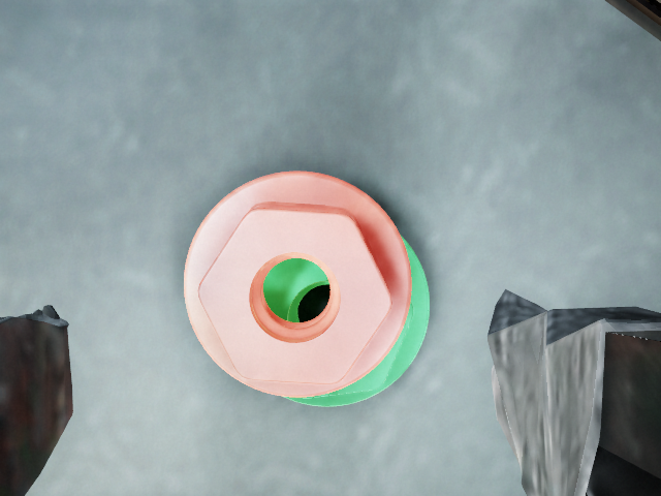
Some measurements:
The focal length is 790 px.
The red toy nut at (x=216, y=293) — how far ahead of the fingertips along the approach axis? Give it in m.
0.016 metres.

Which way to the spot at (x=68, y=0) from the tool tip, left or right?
Left.

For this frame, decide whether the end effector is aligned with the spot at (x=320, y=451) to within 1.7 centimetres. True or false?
False.

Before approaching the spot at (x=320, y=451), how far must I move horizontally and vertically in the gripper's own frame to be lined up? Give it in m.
Right: 0.004 metres, then down: 0.039 metres.

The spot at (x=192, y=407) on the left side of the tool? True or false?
True.

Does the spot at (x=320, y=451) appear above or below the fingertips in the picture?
Below.

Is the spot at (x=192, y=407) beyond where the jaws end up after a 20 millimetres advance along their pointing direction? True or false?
True.

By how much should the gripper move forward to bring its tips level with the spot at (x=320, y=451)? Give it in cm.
3.4 centimetres.

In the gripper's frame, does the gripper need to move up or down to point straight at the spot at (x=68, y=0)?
Up.

